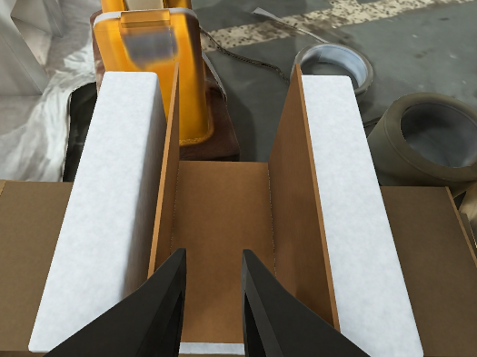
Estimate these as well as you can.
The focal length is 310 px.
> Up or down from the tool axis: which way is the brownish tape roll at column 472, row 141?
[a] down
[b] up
a
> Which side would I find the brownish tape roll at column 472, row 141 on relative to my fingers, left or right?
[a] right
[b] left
a
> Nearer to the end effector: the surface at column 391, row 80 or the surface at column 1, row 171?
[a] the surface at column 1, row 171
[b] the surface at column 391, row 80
a
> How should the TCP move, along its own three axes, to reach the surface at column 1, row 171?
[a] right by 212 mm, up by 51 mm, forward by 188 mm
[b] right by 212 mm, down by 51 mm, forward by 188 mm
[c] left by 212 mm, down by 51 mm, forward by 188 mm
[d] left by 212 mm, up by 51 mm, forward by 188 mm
c
